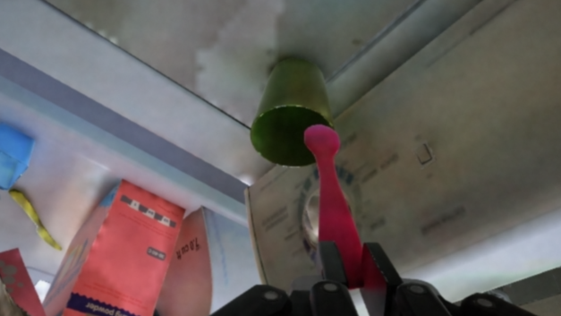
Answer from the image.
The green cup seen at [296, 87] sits 35.1 centimeters from the camera.
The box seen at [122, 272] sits 49.4 centimeters from the camera.
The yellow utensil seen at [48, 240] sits 69.3 centimeters from the camera.
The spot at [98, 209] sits 59.0 centimeters from the camera.
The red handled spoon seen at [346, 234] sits 18.6 centimeters from the camera.
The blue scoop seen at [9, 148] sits 48.0 centimeters from the camera.
